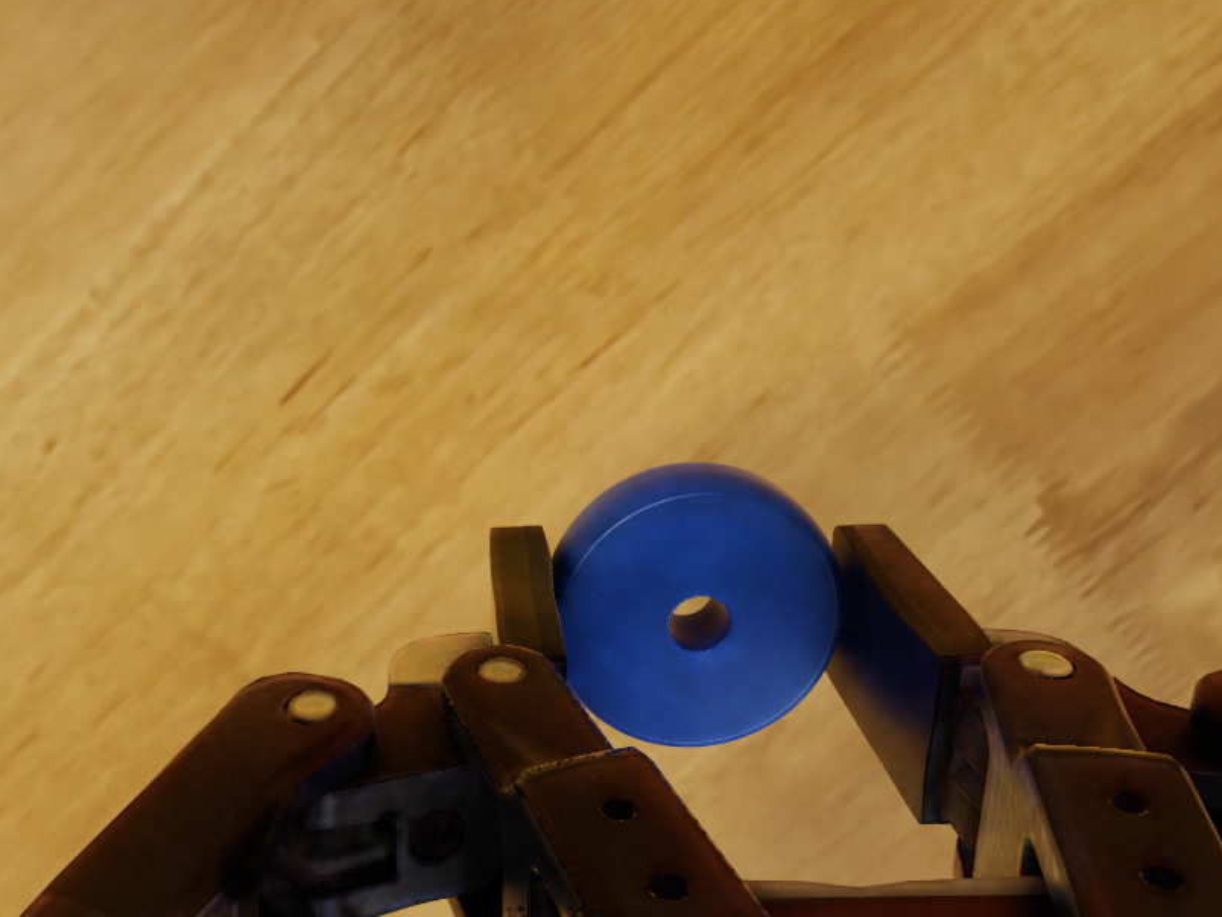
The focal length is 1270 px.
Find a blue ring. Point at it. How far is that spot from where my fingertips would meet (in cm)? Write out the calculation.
Where the fingertips would meet: at (681, 590), depth ≈ 17.3 cm
Blue ring: at (718, 659), depth ≈ 16.3 cm
Forward = object depth - fingertip depth = 16.3 - 17.3 = -1.0 cm
Right of the fingertips ≈ 0.3 cm
Down from the fingertips ≈ 0.8 cm
Straight-line distance = sqrt(forward^2 + right^2 + down^2) = sqrt((-1.0)^2 + 0.3^2 + 0.8^2) = 1.3 cm
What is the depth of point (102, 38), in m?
0.211
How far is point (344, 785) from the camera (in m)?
0.116
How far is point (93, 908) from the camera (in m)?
0.092
